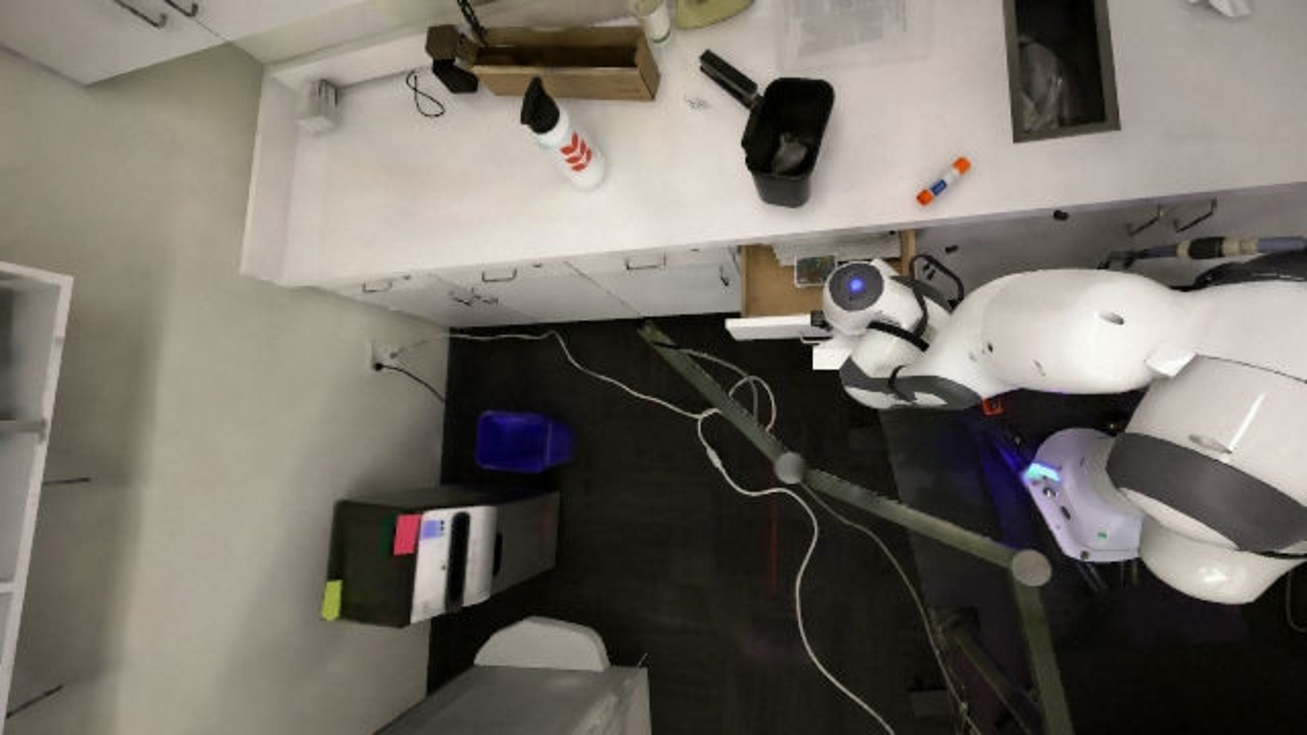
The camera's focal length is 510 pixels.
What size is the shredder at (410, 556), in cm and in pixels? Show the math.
Actual size ≈ 74.0 cm
Edge pixels: (329, 556), (554, 556)
Size in the image = 554 − 329 = 225 px
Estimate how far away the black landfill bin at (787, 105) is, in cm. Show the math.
Actual size ≈ 15.0 cm
Edge pixels: (743, 132), (824, 147)
Size in the image = √((824 − 743)² + (147 − 132)²) = 82 px
Depth = focal length × actual size ÷ size in the image = 510 × 15.0 ÷ 82 = 93.3 cm
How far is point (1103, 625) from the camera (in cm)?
87.9
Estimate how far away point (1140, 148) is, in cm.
89.9
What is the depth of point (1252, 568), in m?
0.502
